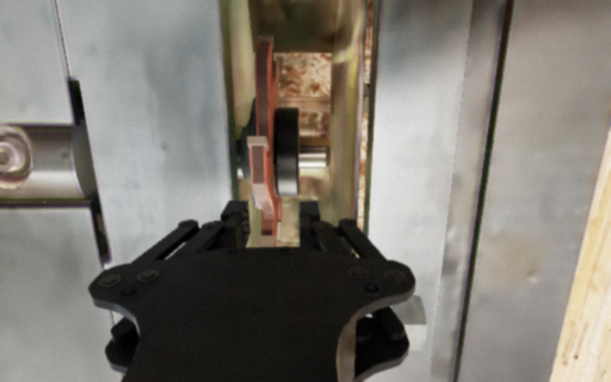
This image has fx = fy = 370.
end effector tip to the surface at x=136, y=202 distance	11.5 centimeters
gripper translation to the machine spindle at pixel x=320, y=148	2.5 centimeters to the right; 0.6 centimeters up; 10.3 centimeters forward
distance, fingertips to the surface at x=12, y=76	18.0 centimeters
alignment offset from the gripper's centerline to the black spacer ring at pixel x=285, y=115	0.1 centimeters to the right; 3.1 centimeters up
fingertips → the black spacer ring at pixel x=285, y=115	10.4 centimeters
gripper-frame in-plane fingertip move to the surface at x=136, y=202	9.5 centimeters to the left; 1.9 centimeters down
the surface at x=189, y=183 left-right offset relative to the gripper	6.0 centimeters to the left
